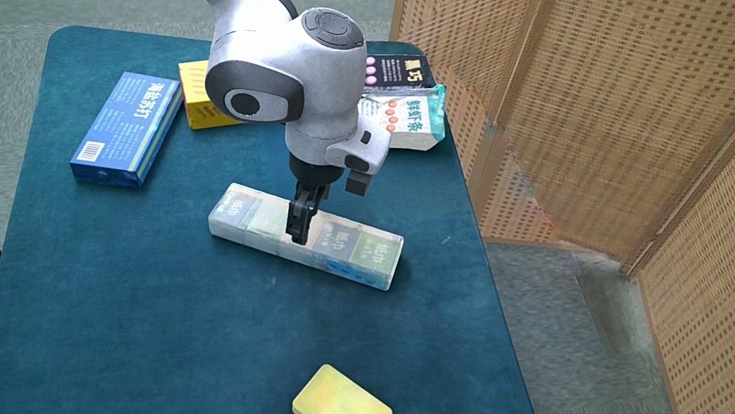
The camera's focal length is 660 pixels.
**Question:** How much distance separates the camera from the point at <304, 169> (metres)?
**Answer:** 0.841 m

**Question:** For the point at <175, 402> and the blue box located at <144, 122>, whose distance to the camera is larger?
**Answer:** the blue box located at <144, 122>

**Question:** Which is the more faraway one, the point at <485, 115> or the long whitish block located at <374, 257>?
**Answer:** the point at <485, 115>

